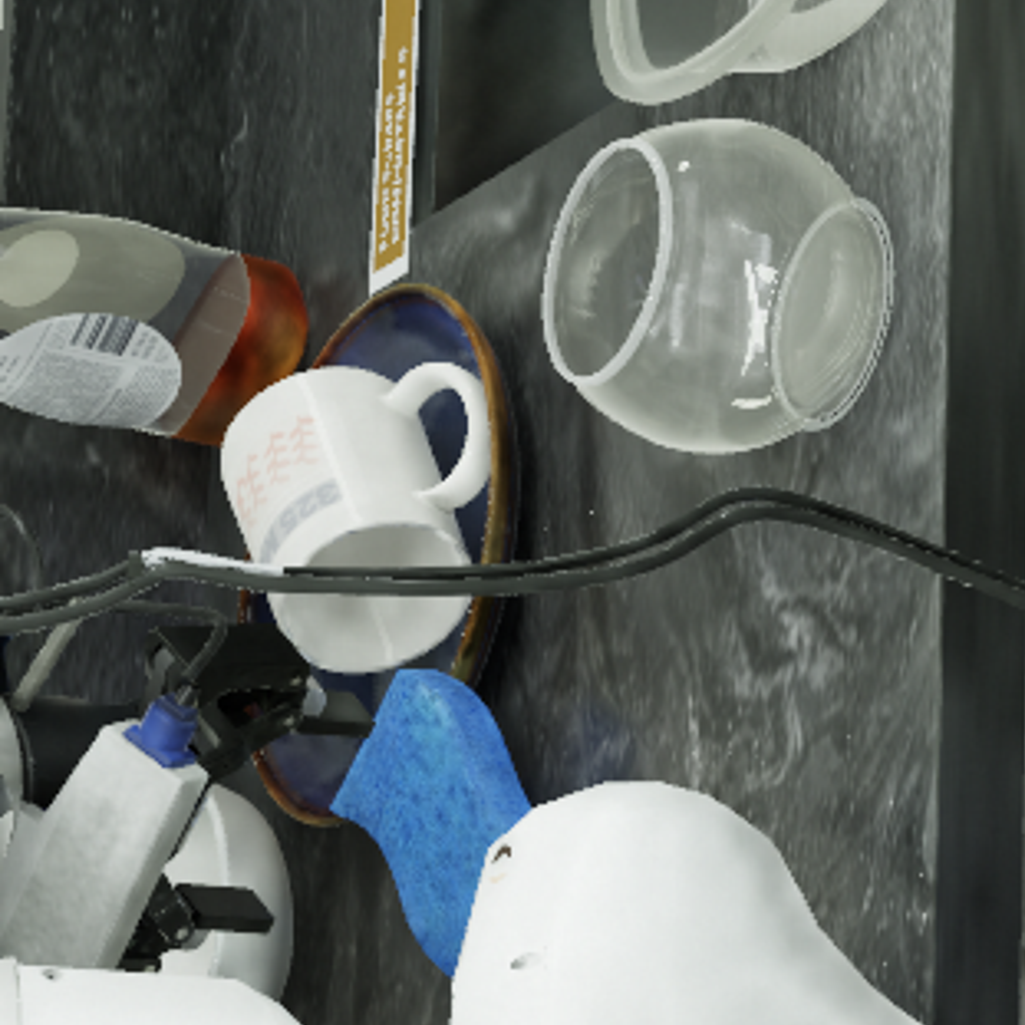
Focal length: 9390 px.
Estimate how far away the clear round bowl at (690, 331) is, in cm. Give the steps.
Actual size ≈ 13.3 cm
Edge pixels: (544, 285), (893, 285)
Size in the image = 893 - 544 = 349 px
Distance = focal length * actual size / size in the image = 9390 * 13.3 / 349 = 357.8 cm
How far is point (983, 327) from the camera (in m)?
3.45
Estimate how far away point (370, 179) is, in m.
3.88
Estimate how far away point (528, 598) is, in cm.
367.9
